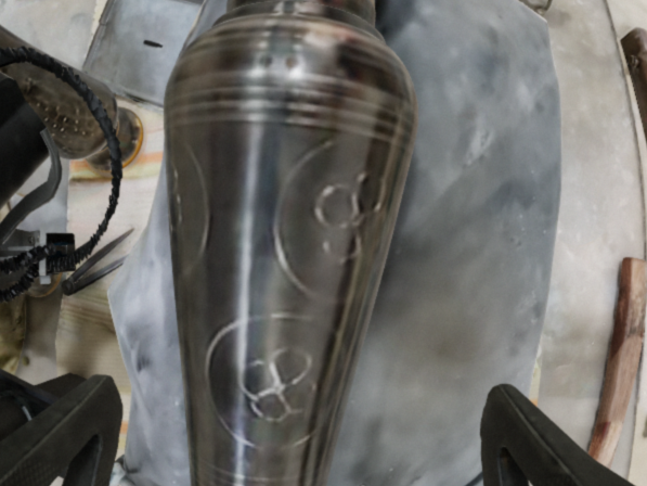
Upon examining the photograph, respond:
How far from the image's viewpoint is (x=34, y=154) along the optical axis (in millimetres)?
179

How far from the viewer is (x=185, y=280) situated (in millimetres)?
133

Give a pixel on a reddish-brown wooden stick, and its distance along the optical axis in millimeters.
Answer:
[625, 375], 435 millimeters

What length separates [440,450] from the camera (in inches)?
8.06

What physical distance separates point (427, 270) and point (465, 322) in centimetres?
3.9

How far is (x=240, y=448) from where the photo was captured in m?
0.133

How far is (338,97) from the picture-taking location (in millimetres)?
114

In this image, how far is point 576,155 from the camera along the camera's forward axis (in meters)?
0.489

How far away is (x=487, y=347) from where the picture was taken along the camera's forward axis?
21.5 centimetres

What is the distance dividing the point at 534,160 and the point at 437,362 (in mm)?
128

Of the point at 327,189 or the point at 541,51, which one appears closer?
the point at 327,189

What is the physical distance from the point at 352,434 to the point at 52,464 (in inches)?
5.84

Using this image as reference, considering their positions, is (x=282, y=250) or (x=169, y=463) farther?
(x=169, y=463)

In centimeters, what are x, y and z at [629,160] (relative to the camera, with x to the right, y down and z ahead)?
(42.5, -11.5, 48.9)

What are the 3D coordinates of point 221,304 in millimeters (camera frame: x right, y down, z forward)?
(-30, 18, 126)

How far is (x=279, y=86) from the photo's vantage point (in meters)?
0.111

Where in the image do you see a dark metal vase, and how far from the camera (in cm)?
(297, 77), 11.1 cm

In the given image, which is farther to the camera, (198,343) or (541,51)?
(541,51)

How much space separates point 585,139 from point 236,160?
21.30 inches
